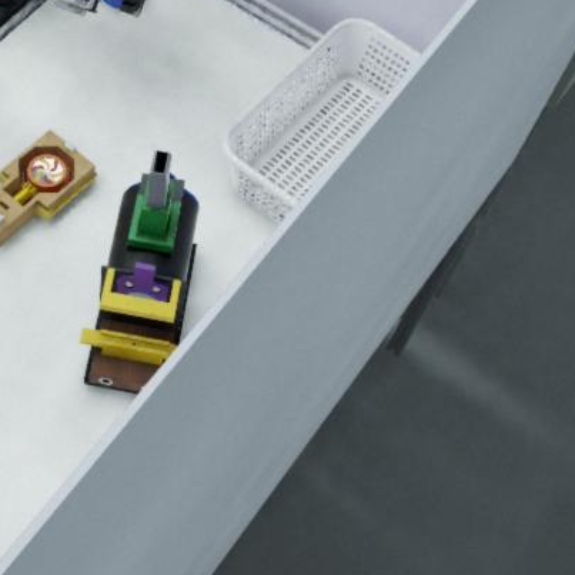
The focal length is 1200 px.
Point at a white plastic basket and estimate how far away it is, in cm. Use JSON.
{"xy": [353, 37], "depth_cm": 182.3}
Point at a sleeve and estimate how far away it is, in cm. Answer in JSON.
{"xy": [157, 224], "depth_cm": 146.5}
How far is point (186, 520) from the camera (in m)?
1.005
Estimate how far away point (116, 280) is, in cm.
150.0
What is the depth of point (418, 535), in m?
2.282
